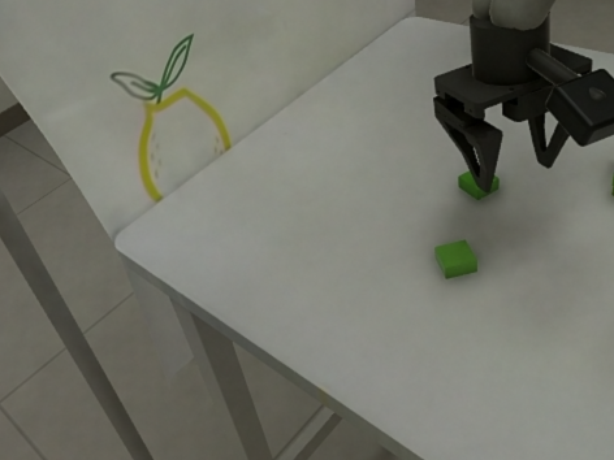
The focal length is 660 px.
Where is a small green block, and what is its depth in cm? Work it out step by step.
Position in the image: (455, 256)
Edge pixels: (437, 263), (474, 255)
Span in pixels = sqrt((474 - 437)^2 + (263 - 255)^2) = 38 px
Real span: about 3.3 cm
Depth = focal length * real span / span in pixels = 660 * 3.3 / 38 = 57.3 cm
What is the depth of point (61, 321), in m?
0.767
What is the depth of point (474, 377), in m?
0.512
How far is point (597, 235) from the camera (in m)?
0.597
